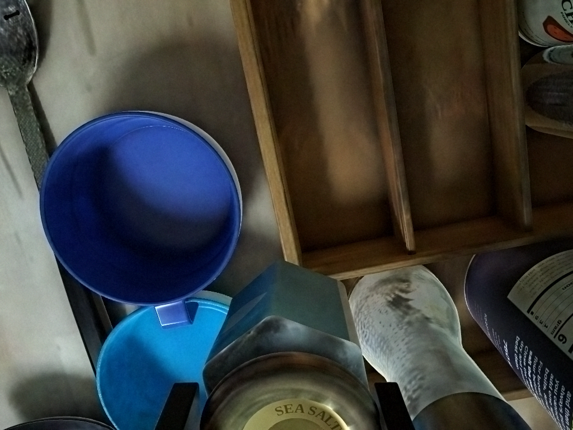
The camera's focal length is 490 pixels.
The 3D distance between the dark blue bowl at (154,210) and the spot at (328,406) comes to 215 mm.
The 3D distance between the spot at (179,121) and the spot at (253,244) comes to 101 mm.
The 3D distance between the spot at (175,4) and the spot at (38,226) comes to 164 mm.
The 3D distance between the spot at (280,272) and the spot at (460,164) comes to 166 mm.
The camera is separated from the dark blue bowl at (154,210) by 313 mm.
